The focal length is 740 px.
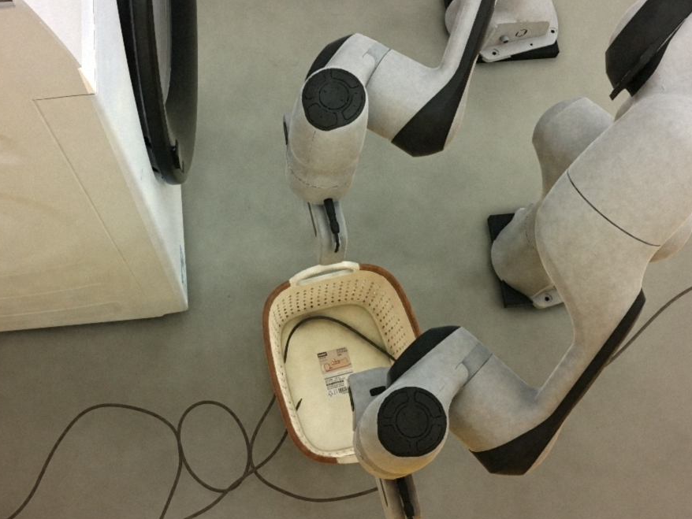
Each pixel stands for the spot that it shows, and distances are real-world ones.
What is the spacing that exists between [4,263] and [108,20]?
416mm

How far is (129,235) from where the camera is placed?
90.1cm

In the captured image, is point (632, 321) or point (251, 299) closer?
point (632, 321)

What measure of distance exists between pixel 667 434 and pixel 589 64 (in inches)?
28.58

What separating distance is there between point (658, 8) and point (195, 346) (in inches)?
34.38

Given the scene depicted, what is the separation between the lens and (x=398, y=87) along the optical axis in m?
0.851

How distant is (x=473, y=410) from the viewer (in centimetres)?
79.0

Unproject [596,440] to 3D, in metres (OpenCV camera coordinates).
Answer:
(0.420, 0.306, 1.277)

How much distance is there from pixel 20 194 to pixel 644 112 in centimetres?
60.3

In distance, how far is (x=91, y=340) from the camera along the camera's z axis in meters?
1.248

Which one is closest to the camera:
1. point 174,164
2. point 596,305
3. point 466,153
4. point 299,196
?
point 596,305

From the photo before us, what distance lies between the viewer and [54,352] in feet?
4.055

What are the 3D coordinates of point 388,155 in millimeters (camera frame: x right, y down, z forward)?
(78, -196, 1413)

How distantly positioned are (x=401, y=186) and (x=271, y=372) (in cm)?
47.2

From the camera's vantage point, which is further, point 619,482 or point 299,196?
point 619,482

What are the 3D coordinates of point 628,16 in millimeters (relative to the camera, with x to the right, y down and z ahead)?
(262, -226, 709)

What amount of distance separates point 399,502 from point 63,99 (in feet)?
1.921

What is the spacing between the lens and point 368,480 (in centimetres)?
122.0

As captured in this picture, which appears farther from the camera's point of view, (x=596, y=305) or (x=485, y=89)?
(x=485, y=89)

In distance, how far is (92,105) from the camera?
61.9cm

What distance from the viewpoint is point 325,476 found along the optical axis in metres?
1.215

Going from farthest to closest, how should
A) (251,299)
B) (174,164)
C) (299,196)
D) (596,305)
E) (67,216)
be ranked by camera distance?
(251,299), (299,196), (174,164), (67,216), (596,305)

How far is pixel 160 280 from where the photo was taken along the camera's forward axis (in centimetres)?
108.2
